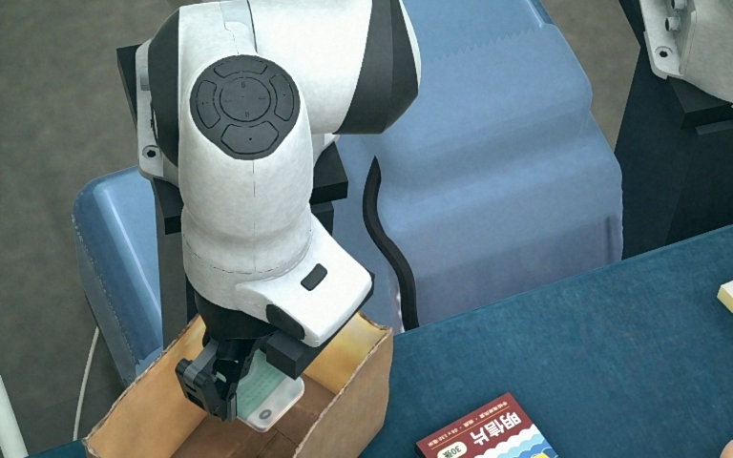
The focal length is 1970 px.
How far apart, point to point, are point <223, 295> and point <310, 56>?
[A] 0.17 m
[B] 0.09 m

A

Need depth of point <94, 454> from the camera.
[A] 2.88 m
[B] 1.46 m

B

What depth would a depth sensor at the camera report for point <198, 225>?
[A] 0.36 m
[B] 0.55 m
[C] 0.84 m
[D] 1.29 m

D

what depth is point <265, 324> at
[A] 2.33 m
[B] 1.37 m

B

From where this photo was taken, how far away is point <223, 295>?
[A] 0.79 m
[B] 0.47 m
[C] 1.33 m
[D] 0.28 m

C

Depth reading at point <353, 32>?
[A] 0.61 m
[B] 1.30 m

B

